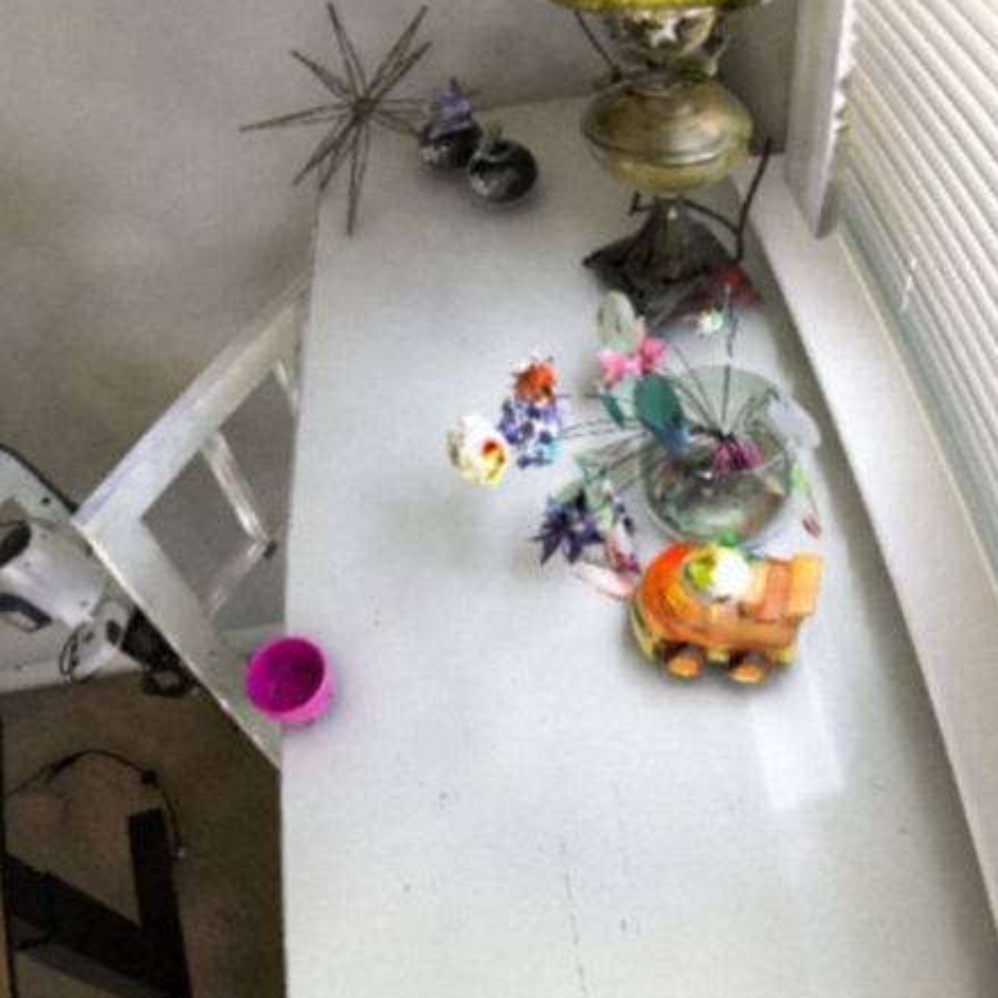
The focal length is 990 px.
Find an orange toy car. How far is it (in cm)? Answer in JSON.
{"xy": [696, 587], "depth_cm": 62.0}
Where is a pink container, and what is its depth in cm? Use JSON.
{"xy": [283, 669], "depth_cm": 66.9}
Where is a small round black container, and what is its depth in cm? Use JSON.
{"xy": [489, 169], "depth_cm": 87.5}
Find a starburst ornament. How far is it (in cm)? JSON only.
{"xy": [364, 110], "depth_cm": 85.9}
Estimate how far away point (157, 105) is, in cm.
92.5
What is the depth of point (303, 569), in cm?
71.9
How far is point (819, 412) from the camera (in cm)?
76.3
